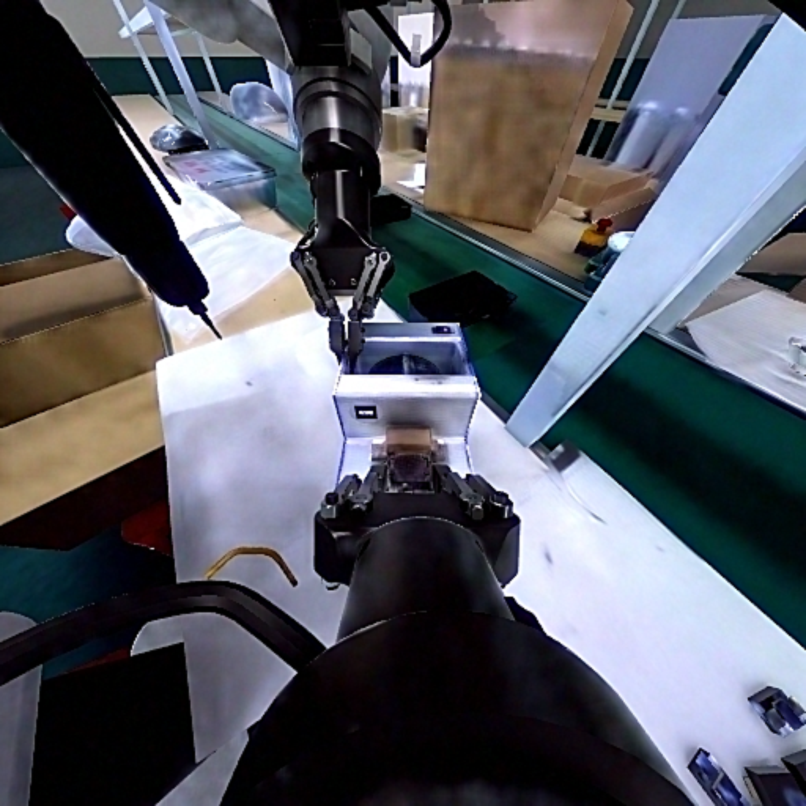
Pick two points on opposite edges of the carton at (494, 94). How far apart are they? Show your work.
True size ≈ 43.3 cm
Opposite edges: (429, 73), (587, 124)
Apparent size = √((587 − 429)² + (124 − 73)²) = 166 px
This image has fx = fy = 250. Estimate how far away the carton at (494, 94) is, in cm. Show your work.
Depth = focal length × true size / apparent size = 250 × 43.3 / 166 = 65.2 cm
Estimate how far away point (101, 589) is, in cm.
85.8
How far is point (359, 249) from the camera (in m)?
0.223
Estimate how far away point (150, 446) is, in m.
0.533
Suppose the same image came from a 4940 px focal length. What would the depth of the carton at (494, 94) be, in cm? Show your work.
Depth = focal length × true size / apparent size = 4940 × 43.3 / 166 = 1288.6 cm
